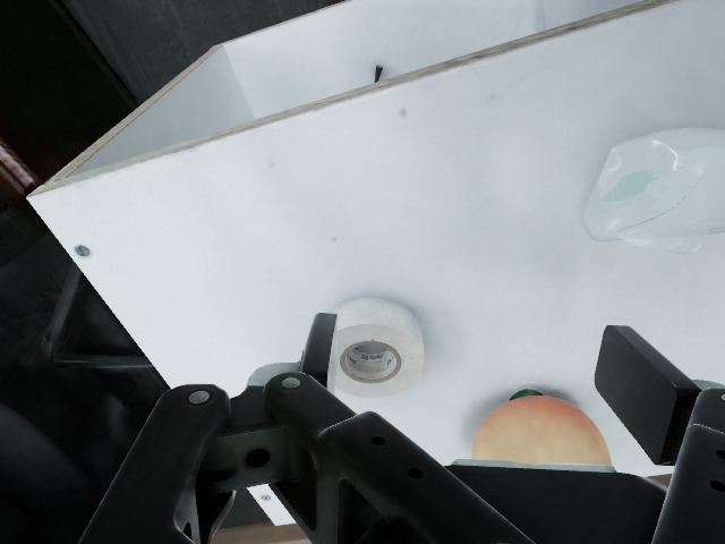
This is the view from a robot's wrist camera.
Q1. How do the clear plastic bag at (x=653, y=211) and the spot at (x=143, y=500) compare, which is closer to the camera? Format: JSON
A1. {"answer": "spot at (x=143, y=500)"}

Q2. The spot at (x=40, y=482) vs the spot at (x=689, y=125): is the first one farther from the camera? Format: JSON
A2. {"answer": true}

Q3. When you look at this picture and think about how far things are from the camera, which would you say is nearer, the spot at (x=47, y=121) or the spot at (x=158, y=414)? Format: JSON
A3. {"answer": "spot at (x=158, y=414)"}

Q4. For this image, determine the depth of the spot at (x=453, y=263). (Unit: cm) Format: JSON
A4. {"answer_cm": 24.4}

